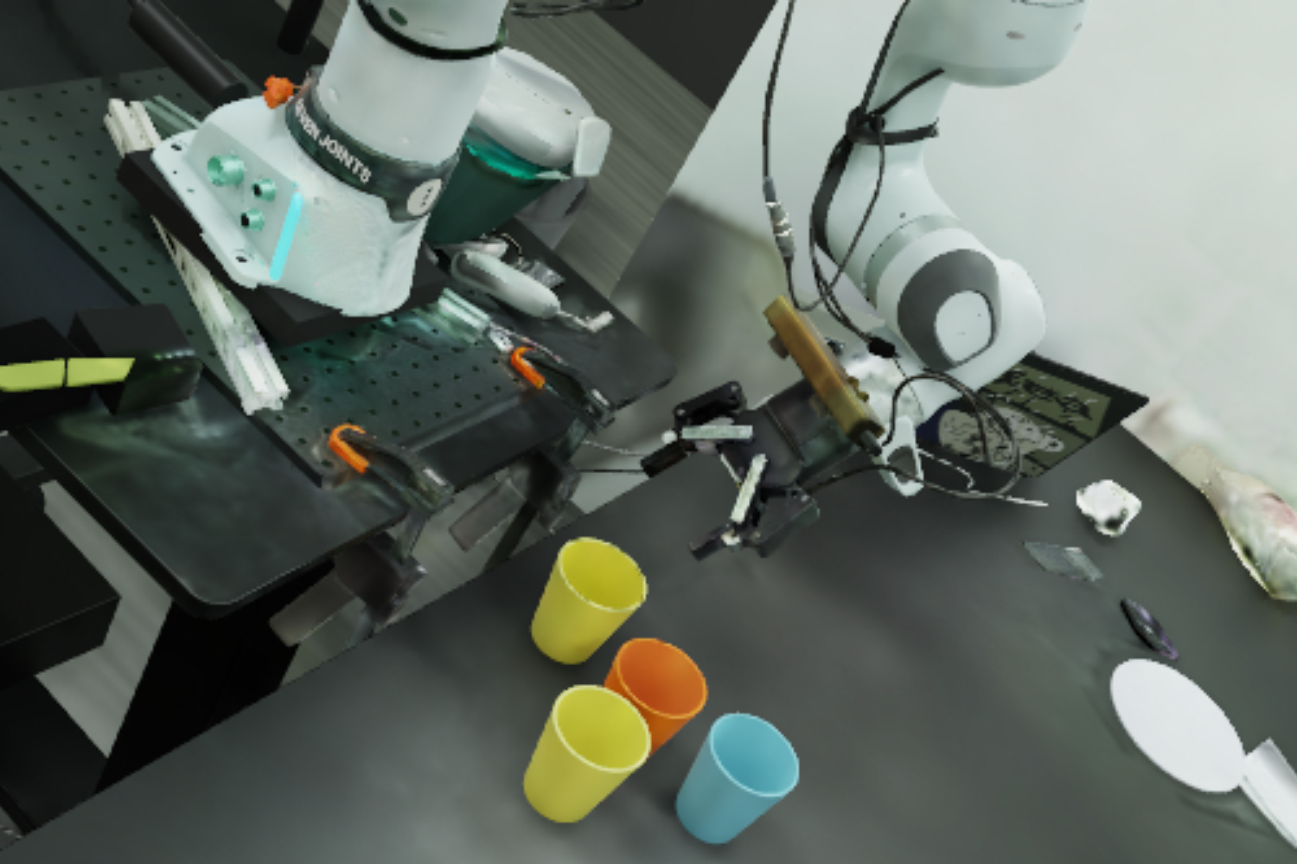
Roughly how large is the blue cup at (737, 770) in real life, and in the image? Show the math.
True span ≈ 10.2 cm
Edges: (684, 825), (777, 731)
Apparent span = sqrt((777 - 684)^2 + (825 - 731)^2) = 132 px
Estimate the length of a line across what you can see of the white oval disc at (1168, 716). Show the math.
True span ≈ 17.1 cm
Edges: (1118, 667), (1237, 785)
Apparent span = sqrt((1237 - 1118)^2 + (785 - 667)^2) = 168 px
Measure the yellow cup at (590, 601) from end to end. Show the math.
True span ≈ 10.4 cm
Edges: (566, 663), (614, 545)
Apparent span = sqrt((614 - 566)^2 + (663 - 545)^2) = 127 px
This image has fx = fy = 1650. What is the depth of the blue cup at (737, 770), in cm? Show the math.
Depth = focal length * true span / apparent span = 1650 * 10.2 / 132 = 127.5 cm
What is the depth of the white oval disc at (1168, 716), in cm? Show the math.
Depth = focal length * true span / apparent span = 1650 * 17.1 / 168 = 167.9 cm
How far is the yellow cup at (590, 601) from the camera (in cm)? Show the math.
Depth = focal length * true span / apparent span = 1650 * 10.4 / 127 = 135.1 cm
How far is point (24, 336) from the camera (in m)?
1.127
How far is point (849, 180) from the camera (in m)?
1.294
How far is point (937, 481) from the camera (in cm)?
185.3
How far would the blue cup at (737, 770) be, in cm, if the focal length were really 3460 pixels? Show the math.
Depth = focal length * true span / apparent span = 3460 * 10.2 / 132 = 267.4 cm
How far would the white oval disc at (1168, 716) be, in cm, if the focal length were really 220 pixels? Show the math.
Depth = focal length * true span / apparent span = 220 * 17.1 / 168 = 22.4 cm
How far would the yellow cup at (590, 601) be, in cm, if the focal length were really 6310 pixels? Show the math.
Depth = focal length * true span / apparent span = 6310 * 10.4 / 127 = 516.7 cm
